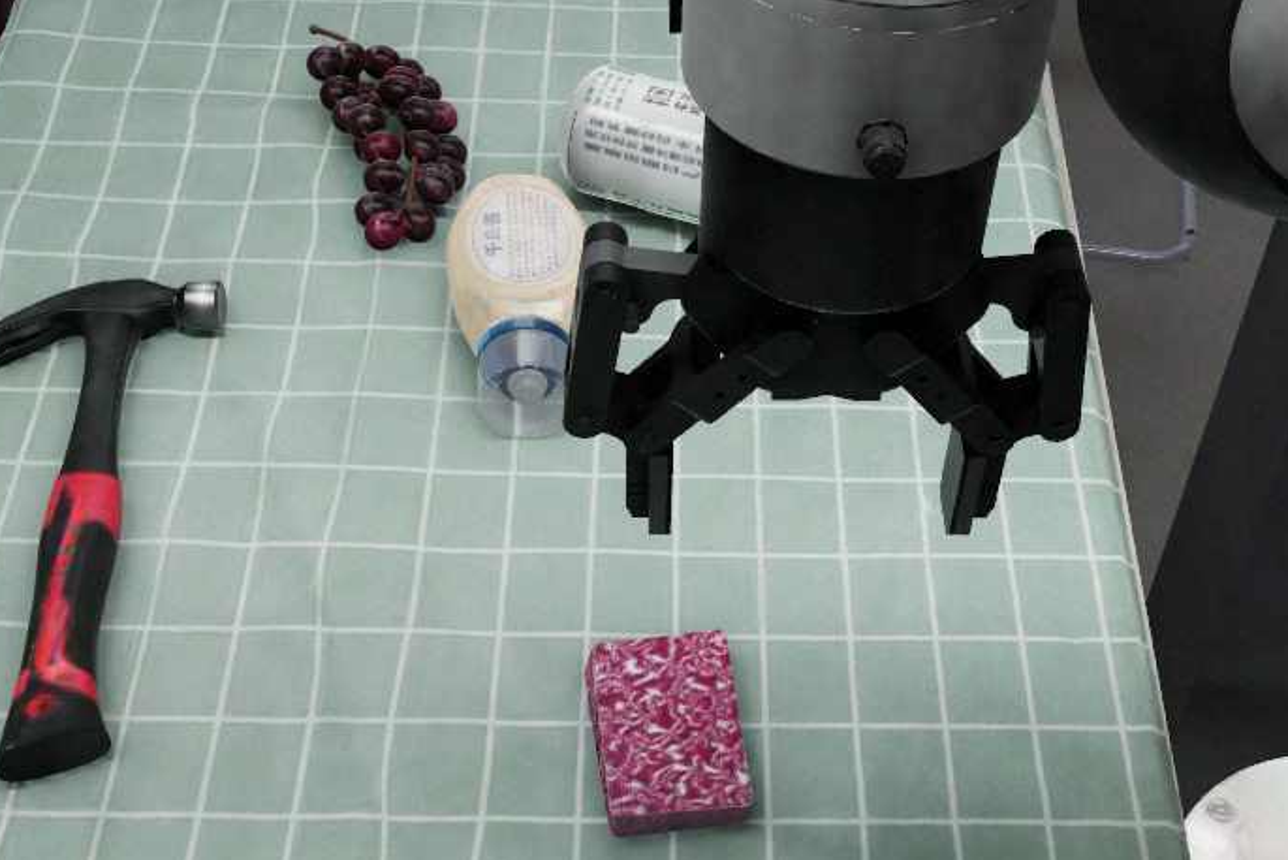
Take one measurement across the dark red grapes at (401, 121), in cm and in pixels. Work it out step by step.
True span ≈ 5.7 cm
Edge pixels: (353, 138), (452, 105)
Span in pixels = √((452 - 353)² + (138 - 105)²) = 104 px
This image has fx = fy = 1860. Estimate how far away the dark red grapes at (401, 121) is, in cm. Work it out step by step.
Depth = focal length · true span / span in pixels = 1860 · 5.7 / 104 = 101.9 cm
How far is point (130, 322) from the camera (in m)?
0.911
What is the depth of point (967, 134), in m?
0.423
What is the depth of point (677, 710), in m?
0.779
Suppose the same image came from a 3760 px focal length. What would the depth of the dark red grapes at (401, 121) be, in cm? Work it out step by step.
Depth = focal length · true span / span in pixels = 3760 · 5.7 / 104 = 206.1 cm
